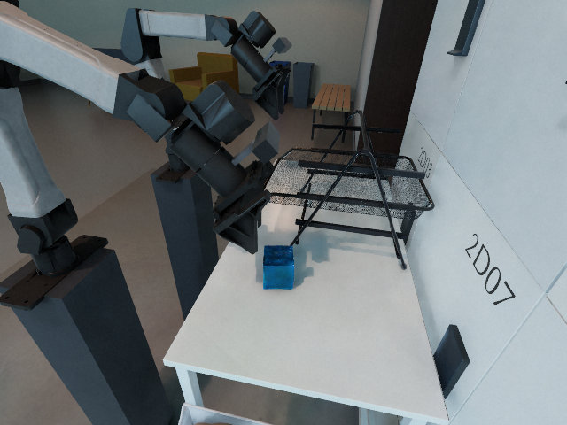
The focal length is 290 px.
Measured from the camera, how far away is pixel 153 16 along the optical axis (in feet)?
2.457

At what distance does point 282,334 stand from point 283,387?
0.080m

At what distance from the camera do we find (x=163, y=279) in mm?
1588

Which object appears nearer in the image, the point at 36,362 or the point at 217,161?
the point at 217,161

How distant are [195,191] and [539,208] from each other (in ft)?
2.910

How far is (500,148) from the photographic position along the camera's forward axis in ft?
1.254

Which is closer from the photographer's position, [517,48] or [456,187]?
[517,48]

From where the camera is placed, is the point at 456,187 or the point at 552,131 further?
the point at 456,187

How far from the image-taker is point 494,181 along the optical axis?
1.261 feet

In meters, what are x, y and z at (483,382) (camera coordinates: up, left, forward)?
(-0.204, -0.240, 0.352)

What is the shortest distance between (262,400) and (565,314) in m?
1.089

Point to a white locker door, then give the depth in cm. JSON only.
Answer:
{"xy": [446, 88], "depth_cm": 61.3}

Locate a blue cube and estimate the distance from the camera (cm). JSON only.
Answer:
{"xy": [273, 271], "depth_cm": 52.8}

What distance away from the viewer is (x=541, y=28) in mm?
331

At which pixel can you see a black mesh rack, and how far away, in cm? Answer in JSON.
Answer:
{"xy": [386, 173], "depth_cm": 51.2}

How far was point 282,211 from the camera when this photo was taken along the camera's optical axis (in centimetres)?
78.9

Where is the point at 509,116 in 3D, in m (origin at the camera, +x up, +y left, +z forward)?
(0.122, -0.286, 0.370)

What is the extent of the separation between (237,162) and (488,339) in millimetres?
396

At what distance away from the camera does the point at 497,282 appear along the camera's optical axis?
0.351 meters

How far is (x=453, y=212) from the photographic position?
50.0 cm
